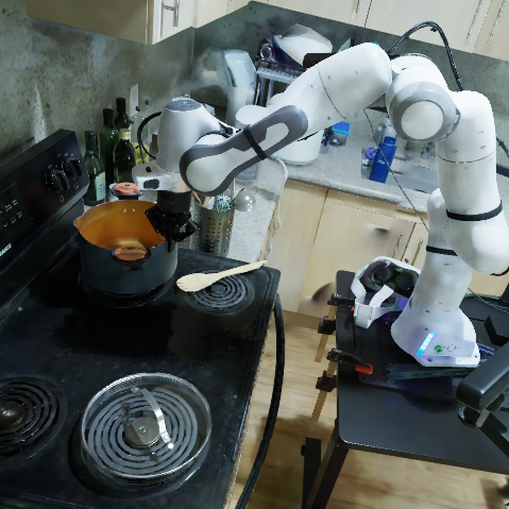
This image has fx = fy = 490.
Does the glass lid seen at (167, 435) have a width larger than 0.09 m?
yes
between the glass lid seen at (167, 435) and the pot seen at (108, 231) which is further from camera
the pot
